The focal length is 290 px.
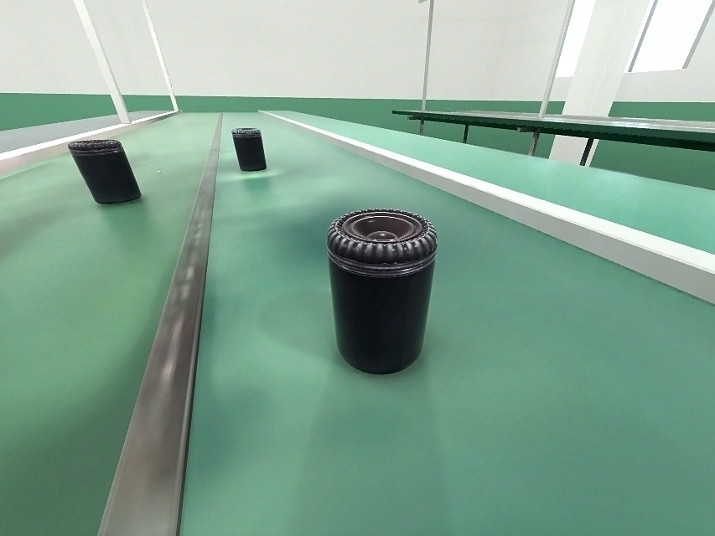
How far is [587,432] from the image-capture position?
5.46 inches

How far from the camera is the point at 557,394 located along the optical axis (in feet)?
0.52

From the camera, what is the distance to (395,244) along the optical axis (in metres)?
0.13

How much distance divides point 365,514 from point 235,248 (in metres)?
0.29

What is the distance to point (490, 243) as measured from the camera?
333 millimetres

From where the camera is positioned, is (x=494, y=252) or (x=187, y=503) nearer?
(x=187, y=503)

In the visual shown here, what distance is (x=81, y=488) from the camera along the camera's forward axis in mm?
134

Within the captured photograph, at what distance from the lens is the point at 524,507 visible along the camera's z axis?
11.5 cm

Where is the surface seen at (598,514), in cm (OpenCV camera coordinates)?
(10.0, 10.2, 11.1)

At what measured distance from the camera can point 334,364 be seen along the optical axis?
18.5cm

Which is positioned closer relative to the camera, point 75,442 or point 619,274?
point 75,442

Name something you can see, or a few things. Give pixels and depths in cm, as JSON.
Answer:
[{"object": "black cylinder", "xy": [243, 139], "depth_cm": 65.0}, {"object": "black housing", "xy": [363, 270], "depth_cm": 13.7}, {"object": "white rail", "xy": [11, 162], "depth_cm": 71.6}]

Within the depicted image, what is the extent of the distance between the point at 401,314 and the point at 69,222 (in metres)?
0.50

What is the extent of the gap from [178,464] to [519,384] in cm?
18.2

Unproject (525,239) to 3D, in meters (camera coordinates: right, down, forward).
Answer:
(0.212, -0.036, 0.341)

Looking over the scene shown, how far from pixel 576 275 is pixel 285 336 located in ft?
0.91

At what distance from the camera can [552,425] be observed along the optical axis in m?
0.14

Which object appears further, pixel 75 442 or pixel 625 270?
pixel 625 270
